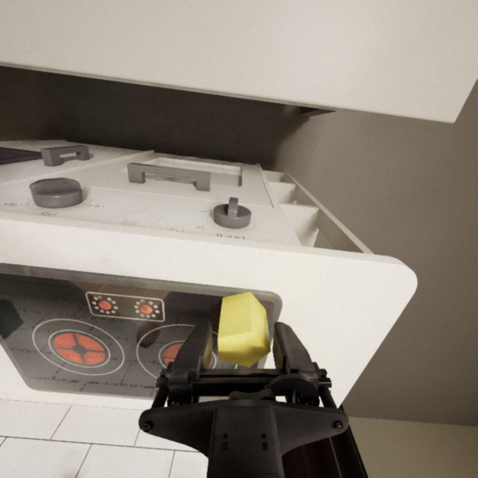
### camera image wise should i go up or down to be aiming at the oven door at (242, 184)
Up.

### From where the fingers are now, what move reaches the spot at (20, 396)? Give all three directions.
Left 0.29 m / down 0.15 m / forward 0.07 m.

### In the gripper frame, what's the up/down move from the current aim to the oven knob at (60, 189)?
Up 0.11 m.

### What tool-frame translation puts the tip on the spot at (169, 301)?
Left 0.06 m / up 0.01 m / forward 0.02 m.

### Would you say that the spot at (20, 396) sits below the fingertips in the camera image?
Yes.

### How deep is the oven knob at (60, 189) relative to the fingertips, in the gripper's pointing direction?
0.07 m.

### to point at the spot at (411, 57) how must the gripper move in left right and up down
Right 0.16 m / up 0.23 m.

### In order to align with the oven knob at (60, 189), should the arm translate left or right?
Left.

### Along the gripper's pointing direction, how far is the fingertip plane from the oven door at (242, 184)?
0.25 m.

